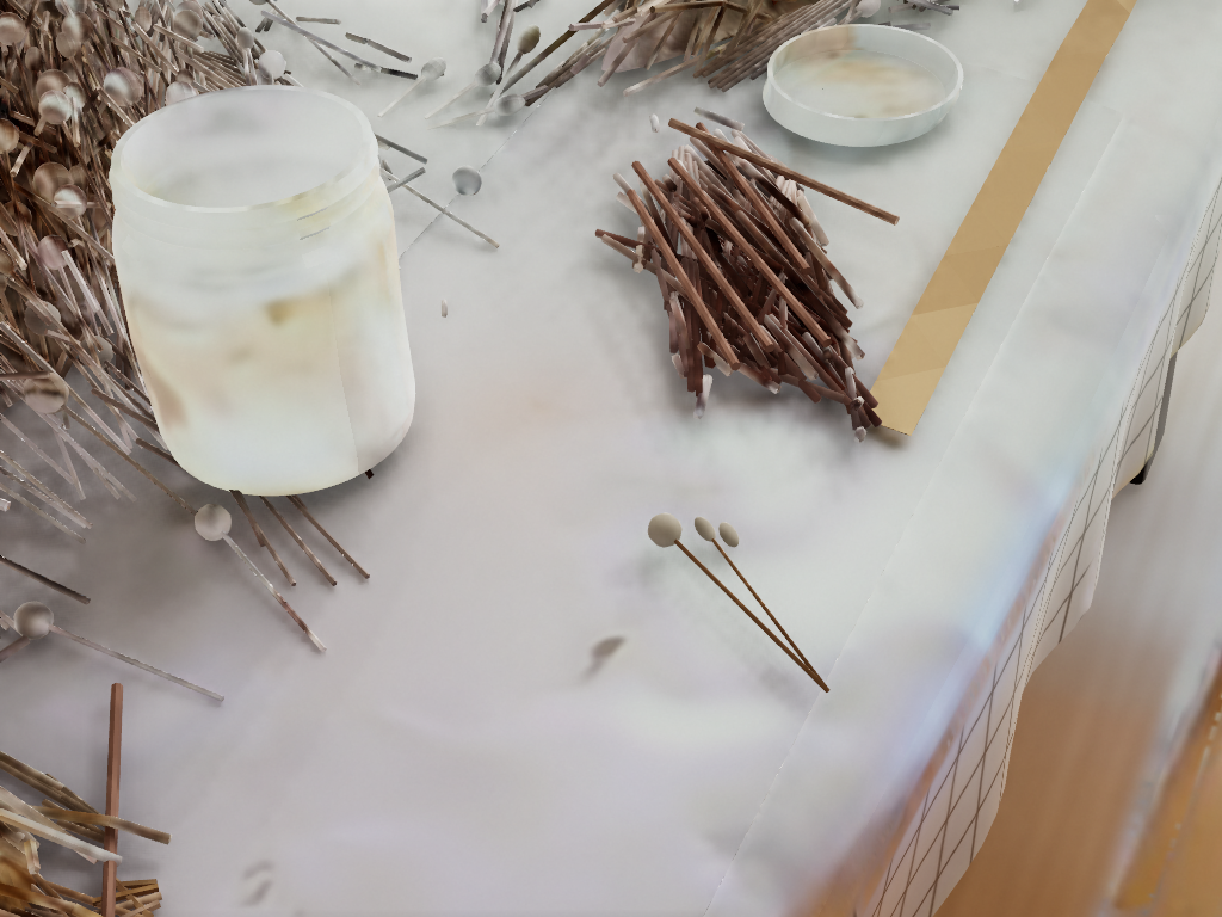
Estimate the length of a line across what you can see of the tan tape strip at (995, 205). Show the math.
Real size ≈ 1.5 cm
Edge pixels: (976, 195), (1021, 219)
Apparent size = √((1021 − 976)² + (219 − 195)²) = 51 px
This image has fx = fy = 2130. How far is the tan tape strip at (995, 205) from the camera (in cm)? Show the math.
Distance from the camera = focal length × real size ÷ apparent size = 2130 × 1.5 ÷ 51 = 62.6 cm
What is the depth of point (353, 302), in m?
0.470
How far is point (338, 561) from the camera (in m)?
0.483
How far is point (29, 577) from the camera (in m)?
0.483
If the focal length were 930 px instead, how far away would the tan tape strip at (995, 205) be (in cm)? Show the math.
Distance from the camera = focal length × real size ÷ apparent size = 930 × 1.5 ÷ 51 = 27.4 cm
